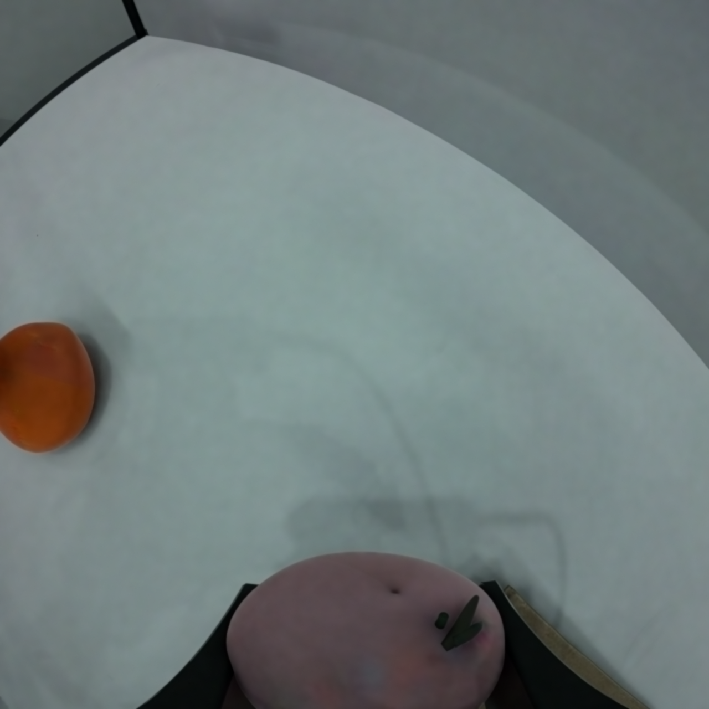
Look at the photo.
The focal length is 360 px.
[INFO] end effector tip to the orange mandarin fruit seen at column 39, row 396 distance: 18.7 centimetres
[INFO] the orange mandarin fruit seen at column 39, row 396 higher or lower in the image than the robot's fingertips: higher
